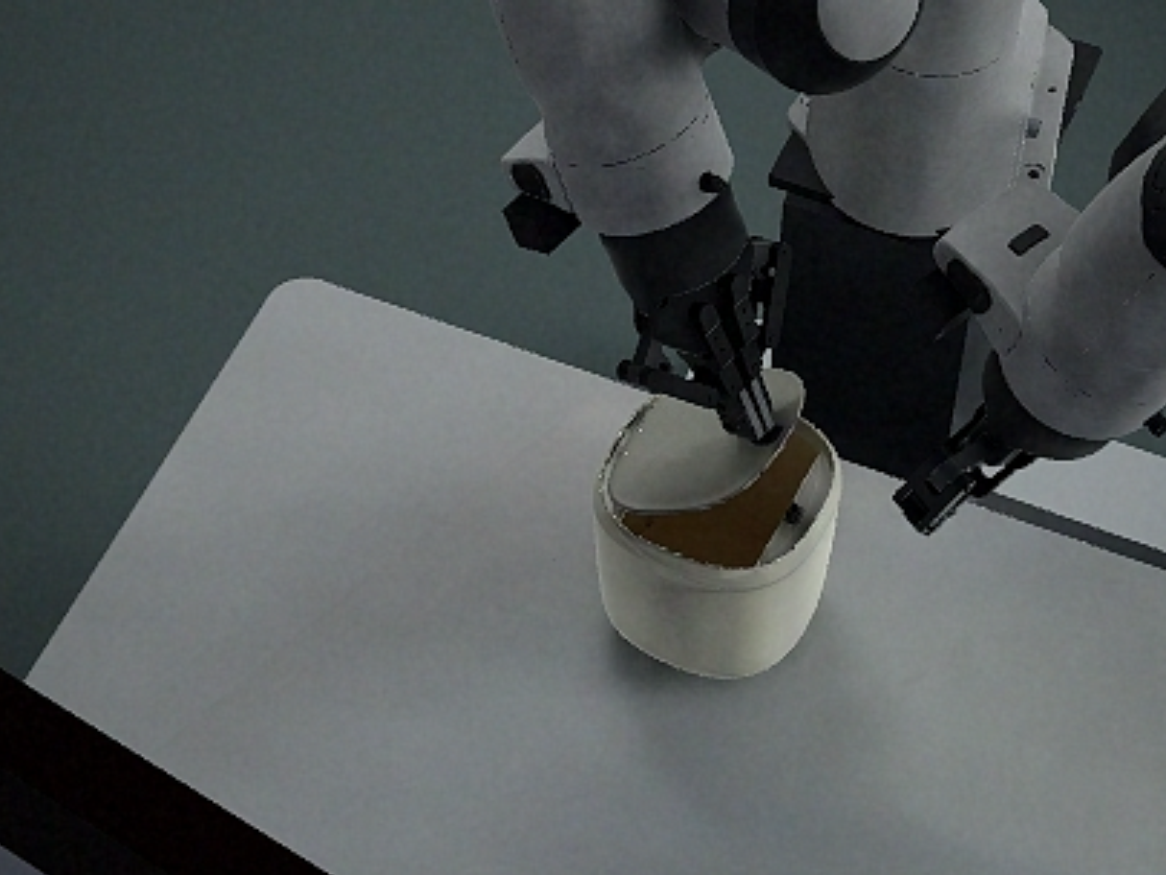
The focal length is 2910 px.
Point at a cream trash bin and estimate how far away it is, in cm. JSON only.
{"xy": [698, 499], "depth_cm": 162.8}
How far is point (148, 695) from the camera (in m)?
1.769
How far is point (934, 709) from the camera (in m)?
1.746
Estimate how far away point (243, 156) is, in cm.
308.3
